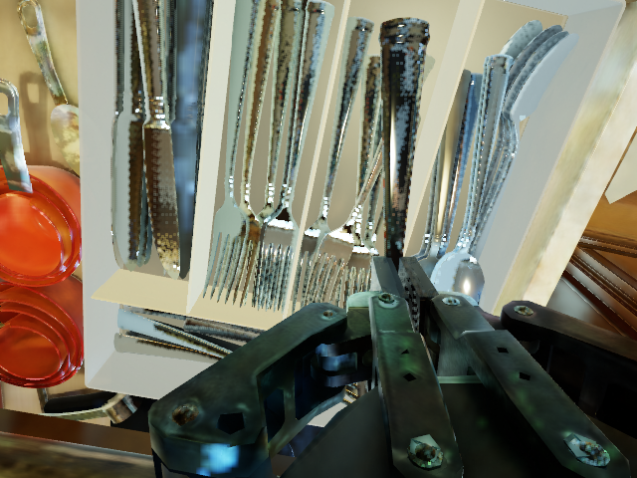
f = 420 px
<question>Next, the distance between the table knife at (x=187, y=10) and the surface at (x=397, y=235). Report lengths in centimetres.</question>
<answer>That's roughly 19.2cm.</answer>
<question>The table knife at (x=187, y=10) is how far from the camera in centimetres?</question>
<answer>Around 24.6cm.</answer>
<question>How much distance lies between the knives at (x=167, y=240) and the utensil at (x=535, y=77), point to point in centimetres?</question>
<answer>27.1cm or so.</answer>
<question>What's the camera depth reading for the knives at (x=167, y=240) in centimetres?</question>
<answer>Estimated at 30.7cm.</answer>
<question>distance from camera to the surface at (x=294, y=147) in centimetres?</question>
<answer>I'd estimate 28.3cm.</answer>
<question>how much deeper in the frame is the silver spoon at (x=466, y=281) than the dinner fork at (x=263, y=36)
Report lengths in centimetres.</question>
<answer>Roughly 4.4cm farther from the camera.</answer>
